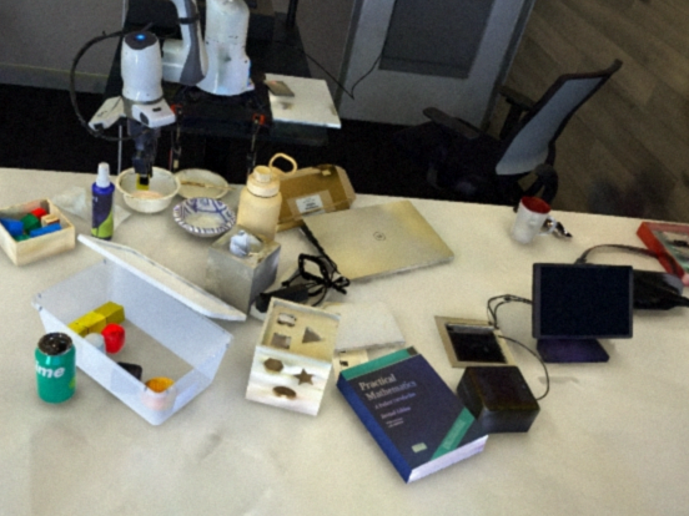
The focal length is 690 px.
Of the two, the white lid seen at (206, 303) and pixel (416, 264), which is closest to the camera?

white lid seen at (206, 303)

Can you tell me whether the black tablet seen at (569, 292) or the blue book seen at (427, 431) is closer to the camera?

blue book

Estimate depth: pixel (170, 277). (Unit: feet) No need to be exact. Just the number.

5

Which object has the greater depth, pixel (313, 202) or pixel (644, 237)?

pixel (644, 237)

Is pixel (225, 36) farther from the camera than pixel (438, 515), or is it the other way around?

pixel (225, 36)

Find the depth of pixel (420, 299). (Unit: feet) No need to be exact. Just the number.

5

